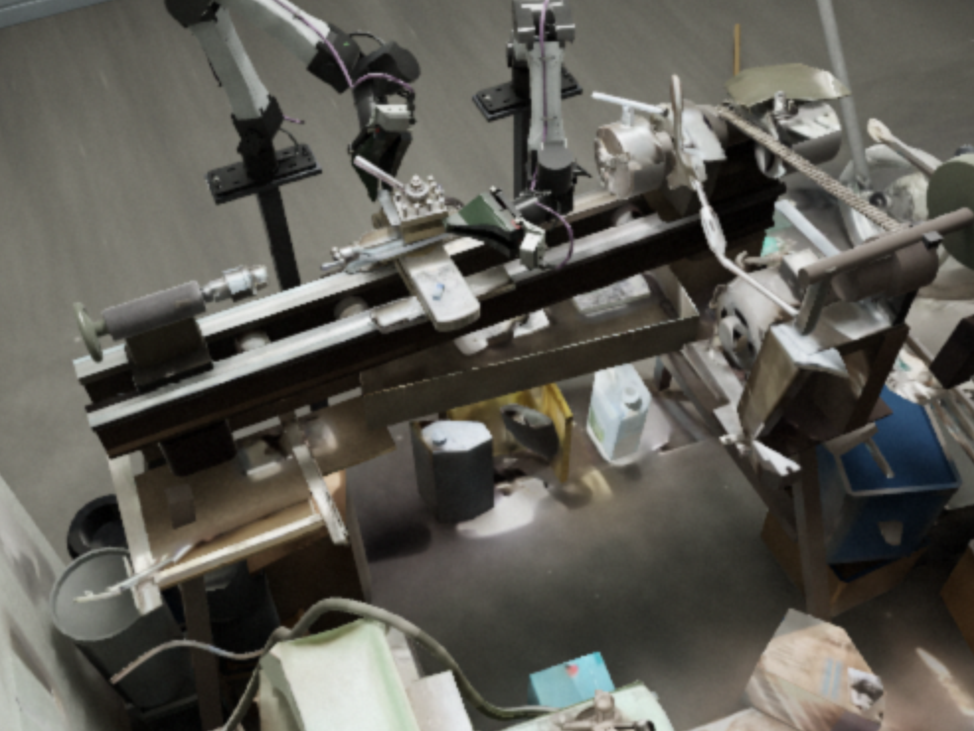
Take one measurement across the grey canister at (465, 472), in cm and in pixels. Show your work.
True size ≈ 21.4 cm
Endpoints: (414, 472), (493, 472)
Size in the image = 493 - 414 = 79 px
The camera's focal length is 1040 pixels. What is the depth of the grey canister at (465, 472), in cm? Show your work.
Depth = focal length × true size / size in the image = 1040 × 21.4 / 79 = 281.7 cm
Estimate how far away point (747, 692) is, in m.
2.426
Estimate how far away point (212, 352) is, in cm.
180.0
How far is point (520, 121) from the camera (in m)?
2.142
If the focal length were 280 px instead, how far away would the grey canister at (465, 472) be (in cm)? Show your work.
Depth = focal length × true size / size in the image = 280 × 21.4 / 79 = 75.8 cm
